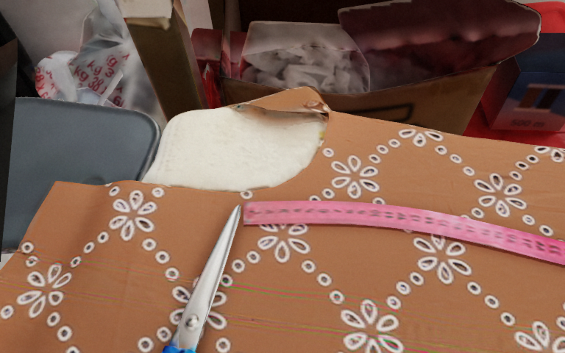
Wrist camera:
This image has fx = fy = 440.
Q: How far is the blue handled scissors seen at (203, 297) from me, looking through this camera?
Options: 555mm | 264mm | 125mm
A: 264mm
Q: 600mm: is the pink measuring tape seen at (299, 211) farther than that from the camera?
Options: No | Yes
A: No
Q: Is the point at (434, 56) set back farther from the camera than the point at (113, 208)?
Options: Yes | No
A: Yes
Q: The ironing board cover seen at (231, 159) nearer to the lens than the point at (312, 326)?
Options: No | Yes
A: No
